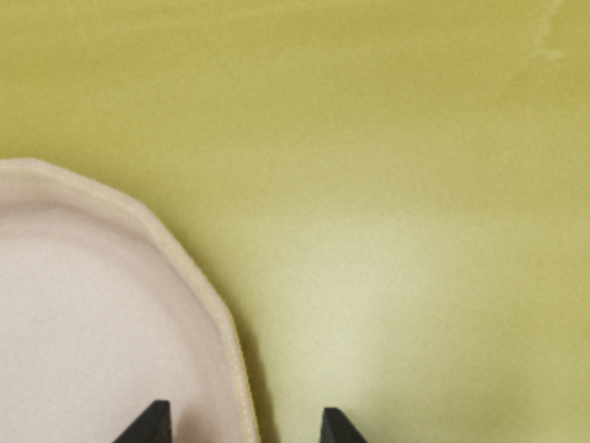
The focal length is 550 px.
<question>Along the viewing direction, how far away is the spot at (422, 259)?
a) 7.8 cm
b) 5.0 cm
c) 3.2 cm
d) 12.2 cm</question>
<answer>d) 12.2 cm</answer>
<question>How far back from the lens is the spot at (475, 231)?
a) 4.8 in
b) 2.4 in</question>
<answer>a) 4.8 in</answer>
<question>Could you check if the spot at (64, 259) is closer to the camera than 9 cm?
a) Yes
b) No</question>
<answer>b) No</answer>
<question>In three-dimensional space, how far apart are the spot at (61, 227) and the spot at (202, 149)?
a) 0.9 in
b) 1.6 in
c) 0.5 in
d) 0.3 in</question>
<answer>b) 1.6 in</answer>
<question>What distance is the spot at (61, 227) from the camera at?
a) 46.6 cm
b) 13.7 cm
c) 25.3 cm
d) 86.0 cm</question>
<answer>b) 13.7 cm</answer>
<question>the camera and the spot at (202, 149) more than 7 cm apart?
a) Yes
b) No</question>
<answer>a) Yes</answer>
